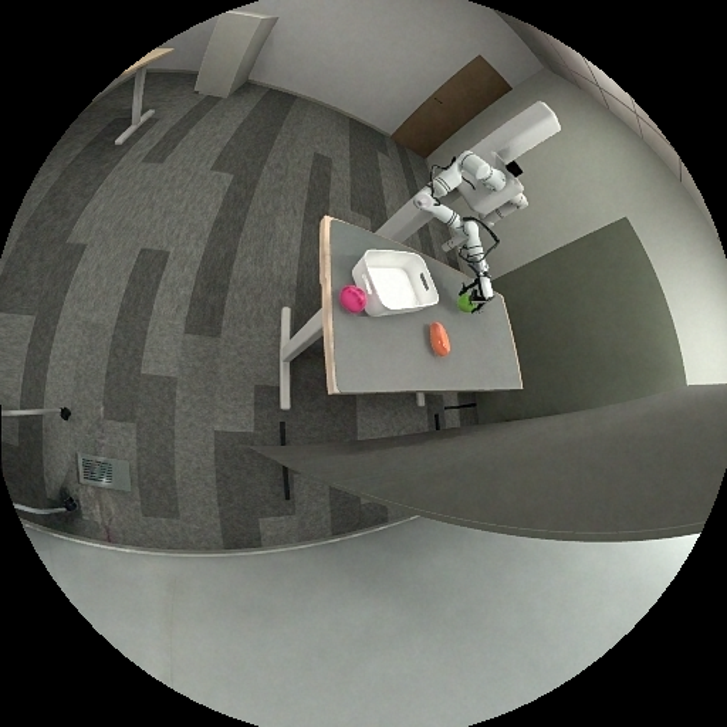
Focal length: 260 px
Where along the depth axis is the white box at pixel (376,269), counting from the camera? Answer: Approximately 86.6 centimeters
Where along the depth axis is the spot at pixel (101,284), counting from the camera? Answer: Approximately 86.8 centimeters
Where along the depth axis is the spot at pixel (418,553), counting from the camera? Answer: Approximately 104.3 centimeters
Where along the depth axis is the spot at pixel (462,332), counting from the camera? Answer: Approximately 106.5 centimeters
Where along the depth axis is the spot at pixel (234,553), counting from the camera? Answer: Approximately 95.2 centimeters
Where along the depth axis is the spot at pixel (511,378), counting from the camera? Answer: Approximately 125.9 centimeters
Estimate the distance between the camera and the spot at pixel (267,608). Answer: Approximately 57.6 centimeters
